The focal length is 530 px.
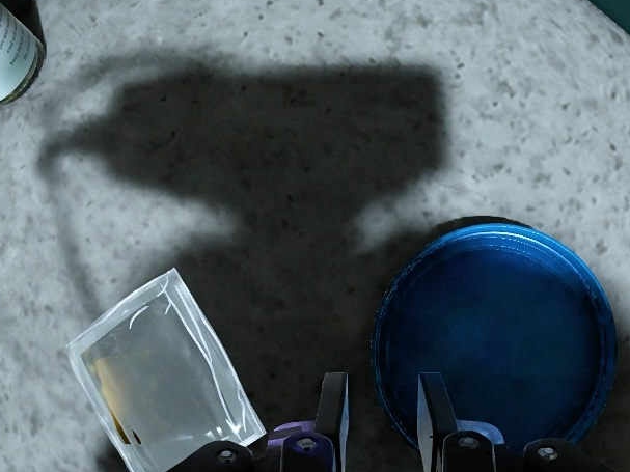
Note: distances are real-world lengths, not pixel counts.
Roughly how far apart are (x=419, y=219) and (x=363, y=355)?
0.190 ft

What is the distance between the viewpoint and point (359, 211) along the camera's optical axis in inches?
8.38

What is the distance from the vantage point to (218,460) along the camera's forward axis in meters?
0.112

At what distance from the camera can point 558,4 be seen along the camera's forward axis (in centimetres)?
22.4

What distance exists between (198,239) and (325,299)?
0.193ft

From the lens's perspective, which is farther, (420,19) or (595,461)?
(420,19)

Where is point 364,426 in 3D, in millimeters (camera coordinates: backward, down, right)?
(-194, 73, 18)

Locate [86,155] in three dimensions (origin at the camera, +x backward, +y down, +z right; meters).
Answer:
(-0.236, -0.040, -0.108)

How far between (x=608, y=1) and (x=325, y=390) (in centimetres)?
21.7

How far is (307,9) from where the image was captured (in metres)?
0.238

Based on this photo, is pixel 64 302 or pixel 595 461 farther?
pixel 64 302

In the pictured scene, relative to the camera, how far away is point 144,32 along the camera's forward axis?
0.810 ft

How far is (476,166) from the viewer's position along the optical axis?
0.211 m

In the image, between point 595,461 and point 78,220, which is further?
point 78,220

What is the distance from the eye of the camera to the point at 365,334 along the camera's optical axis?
0.202 meters

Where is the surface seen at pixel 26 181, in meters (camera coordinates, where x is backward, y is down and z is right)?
(-0.238, -0.030, -0.143)

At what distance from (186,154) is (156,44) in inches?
2.54

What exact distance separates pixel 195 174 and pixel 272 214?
39mm

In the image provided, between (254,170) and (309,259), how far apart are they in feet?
0.148

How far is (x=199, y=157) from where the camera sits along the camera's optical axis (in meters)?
0.227

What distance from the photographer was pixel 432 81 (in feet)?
0.728
